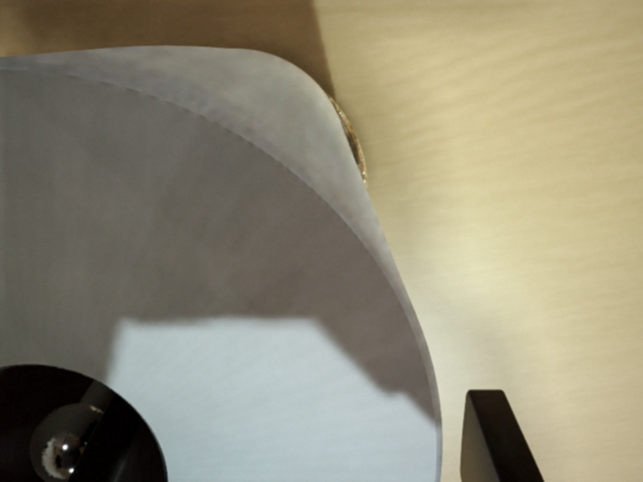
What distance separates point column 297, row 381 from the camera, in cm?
around 10.6 cm

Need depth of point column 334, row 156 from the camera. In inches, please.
around 5.5 in

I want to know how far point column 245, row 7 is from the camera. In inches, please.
around 14.0 in

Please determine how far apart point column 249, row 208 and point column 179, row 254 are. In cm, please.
around 1.3 cm

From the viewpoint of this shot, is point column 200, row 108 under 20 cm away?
yes

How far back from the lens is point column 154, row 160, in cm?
around 9.5 cm

